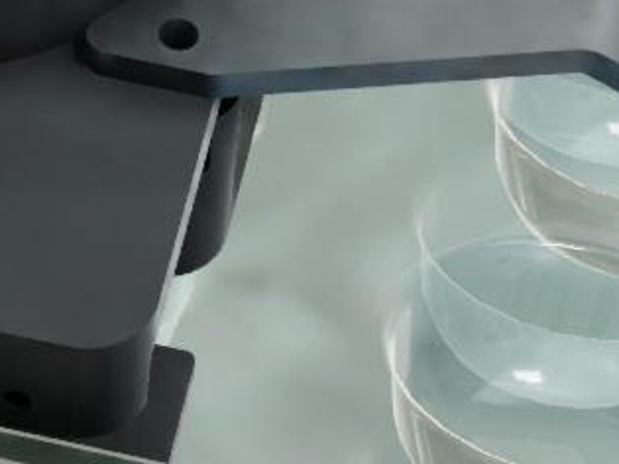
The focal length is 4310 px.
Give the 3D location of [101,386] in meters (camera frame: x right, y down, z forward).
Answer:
(-0.017, 0.012, 0.348)

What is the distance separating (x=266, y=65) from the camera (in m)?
0.358

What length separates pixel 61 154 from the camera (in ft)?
1.163

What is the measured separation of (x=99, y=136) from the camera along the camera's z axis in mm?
356

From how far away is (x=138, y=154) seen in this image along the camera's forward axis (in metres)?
0.355

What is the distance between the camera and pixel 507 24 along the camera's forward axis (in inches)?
14.28

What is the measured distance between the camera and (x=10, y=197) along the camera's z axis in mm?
351

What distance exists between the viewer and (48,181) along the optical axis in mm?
353

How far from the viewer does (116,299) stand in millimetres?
346

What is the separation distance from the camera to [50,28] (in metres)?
0.359
